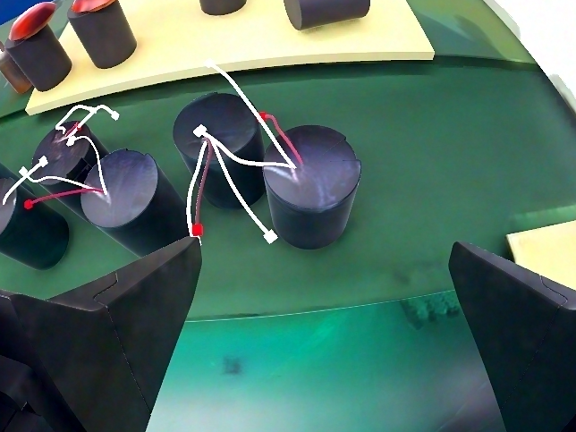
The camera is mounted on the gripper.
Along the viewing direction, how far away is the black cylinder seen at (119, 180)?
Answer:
255 millimeters
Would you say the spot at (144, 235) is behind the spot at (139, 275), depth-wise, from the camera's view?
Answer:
yes
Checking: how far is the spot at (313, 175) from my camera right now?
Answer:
249 millimeters
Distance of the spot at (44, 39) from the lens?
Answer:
342 millimeters
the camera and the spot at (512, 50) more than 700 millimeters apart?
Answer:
no
